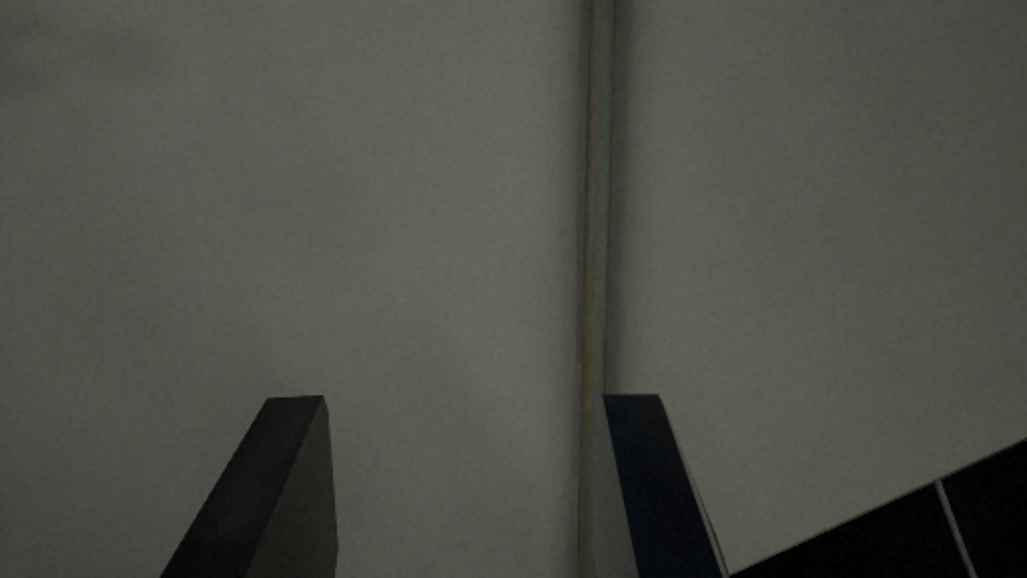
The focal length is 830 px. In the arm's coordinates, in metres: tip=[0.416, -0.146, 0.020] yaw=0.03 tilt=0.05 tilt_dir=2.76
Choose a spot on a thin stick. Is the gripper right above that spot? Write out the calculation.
Thin stick: pixel (600, 207)
Spot straight below the gripper: (506, 263)
Error right in the image ≈ 0.018 m
Error up in the image ≈ 0.012 m
Image right, in the arm's axes = (cos(yaw), sin(yaw)) = (cos(0.03), sin(0.03)) = (1.000, 0.030)
Image up, in the arm's axes = (-sin(yaw), cos(yaw)) = (-0.030, 1.000)
Move = error right × image right + error up × image up = 0.018 × (1.000, 0.030) + 0.012 × (-0.030, 1.000) = (0.018, 0.013) m
Target = tip + move = (0.416, -0.146) + (0.018, 0.013) = (0.434, -0.133) m
Length of the move = √(0.018² + 0.013²) = 0.022 m
Lined up (within 0.02 m)? 0.022 ≥ 0.02, so no
